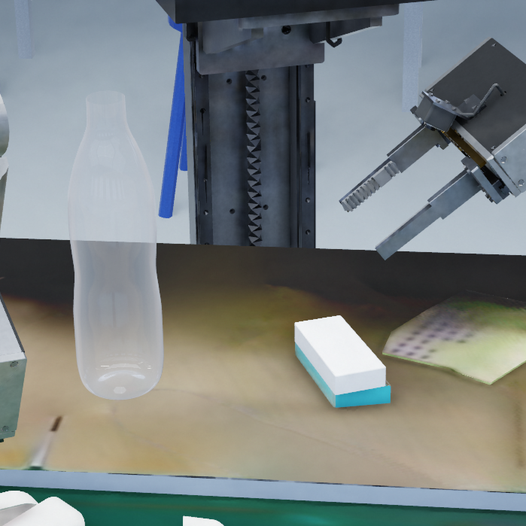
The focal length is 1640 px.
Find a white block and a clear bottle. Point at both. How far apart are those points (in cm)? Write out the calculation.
White block: at (366, 370), depth ≈ 137.7 cm
Clear bottle: at (132, 328), depth ≈ 137.1 cm
Offset across the image ≈ 19.9 cm
Depth offset = 137.7 - 137.1 = 0.6 cm
Distance = √(offset across the image² + depth offset²) = √(19.9² + 0.6²) = 19.9 cm
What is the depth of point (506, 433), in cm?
135.2
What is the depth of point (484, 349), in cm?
148.1
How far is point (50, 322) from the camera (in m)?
1.545
